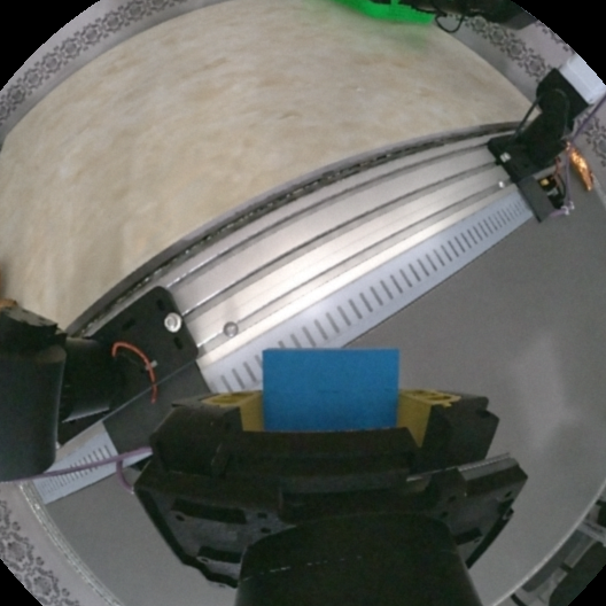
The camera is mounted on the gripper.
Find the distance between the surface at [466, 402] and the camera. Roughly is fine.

~3 inches

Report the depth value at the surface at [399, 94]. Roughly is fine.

~10 inches

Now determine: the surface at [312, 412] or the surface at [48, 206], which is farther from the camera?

the surface at [48, 206]

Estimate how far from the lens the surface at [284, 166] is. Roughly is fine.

~9 inches

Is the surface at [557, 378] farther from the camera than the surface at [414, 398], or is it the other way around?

the surface at [557, 378]

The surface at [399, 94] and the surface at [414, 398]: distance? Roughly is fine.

~15 inches

